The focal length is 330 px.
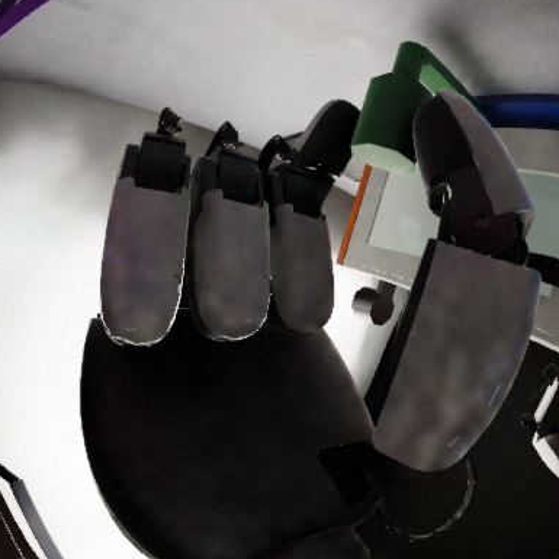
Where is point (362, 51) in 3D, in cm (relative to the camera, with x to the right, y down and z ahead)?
(3.6, -10.9, 12.6)

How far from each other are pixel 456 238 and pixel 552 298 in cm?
6.0

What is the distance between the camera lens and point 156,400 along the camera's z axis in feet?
0.230

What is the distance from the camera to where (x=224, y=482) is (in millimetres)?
60

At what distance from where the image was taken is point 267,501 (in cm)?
6.0

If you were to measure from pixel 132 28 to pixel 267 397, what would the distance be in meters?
0.195

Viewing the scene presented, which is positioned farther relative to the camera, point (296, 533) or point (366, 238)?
point (366, 238)

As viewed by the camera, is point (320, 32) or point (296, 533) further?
point (320, 32)

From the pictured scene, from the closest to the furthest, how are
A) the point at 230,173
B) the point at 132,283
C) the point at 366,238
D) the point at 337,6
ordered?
the point at 132,283, the point at 230,173, the point at 337,6, the point at 366,238

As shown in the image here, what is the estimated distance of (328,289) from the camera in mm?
79

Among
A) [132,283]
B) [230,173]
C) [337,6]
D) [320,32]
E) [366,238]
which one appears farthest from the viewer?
[366,238]

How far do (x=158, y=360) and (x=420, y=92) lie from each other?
116 millimetres

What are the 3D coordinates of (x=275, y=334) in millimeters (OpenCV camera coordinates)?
(-1, 19, 109)

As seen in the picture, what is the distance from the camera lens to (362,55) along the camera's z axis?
129 millimetres

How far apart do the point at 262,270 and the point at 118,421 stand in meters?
0.047

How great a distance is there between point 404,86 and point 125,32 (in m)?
0.152

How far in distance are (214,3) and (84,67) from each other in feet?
0.435

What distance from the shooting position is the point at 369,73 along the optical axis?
0.142m

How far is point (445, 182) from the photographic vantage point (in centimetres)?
7.0

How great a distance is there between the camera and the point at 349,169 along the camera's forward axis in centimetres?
30.2

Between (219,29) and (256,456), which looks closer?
(256,456)

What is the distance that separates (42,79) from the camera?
18.9 centimetres

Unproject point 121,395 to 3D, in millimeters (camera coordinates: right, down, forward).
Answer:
(-38, 26, 68)
